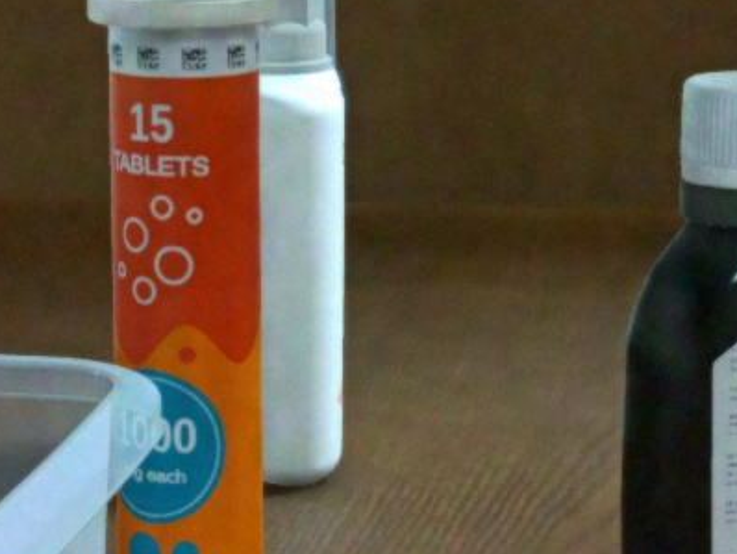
- pixel (334, 369) rearward offset from pixel (169, 17): 19.9 centimetres
- the orange tube at (202, 497) camera distance: 54.1 centimetres
- pixel (517, 264) distance from viewpoint: 99.1 centimetres
- closer: pixel (454, 460) or pixel (132, 519): pixel (132, 519)
- distance the orange tube at (202, 497) to pixel (723, 334): 11.8 centimetres
- pixel (723, 334) camera distance: 59.4 centimetres
